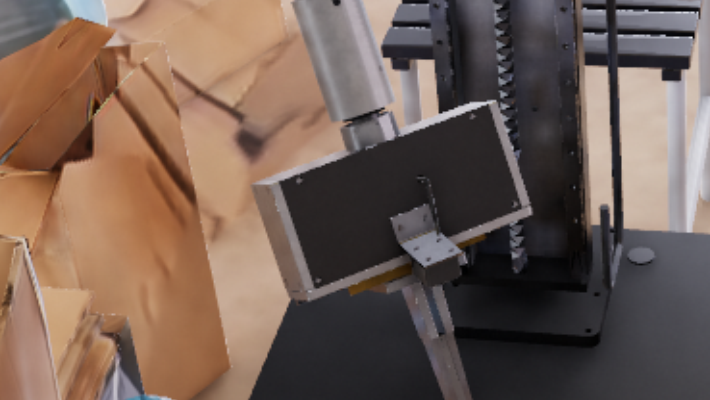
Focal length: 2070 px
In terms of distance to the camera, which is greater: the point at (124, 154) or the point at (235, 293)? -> The point at (235, 293), I'd say.
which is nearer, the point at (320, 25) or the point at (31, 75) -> The closer one is the point at (320, 25).
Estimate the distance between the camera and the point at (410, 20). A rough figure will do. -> The camera is 2.4m from the point at (410, 20).
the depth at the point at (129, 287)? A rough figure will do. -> 2.5m.
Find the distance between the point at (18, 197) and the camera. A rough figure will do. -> I'd estimate 2.3m.
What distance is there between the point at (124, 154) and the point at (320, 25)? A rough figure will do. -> It comes to 1.2m.
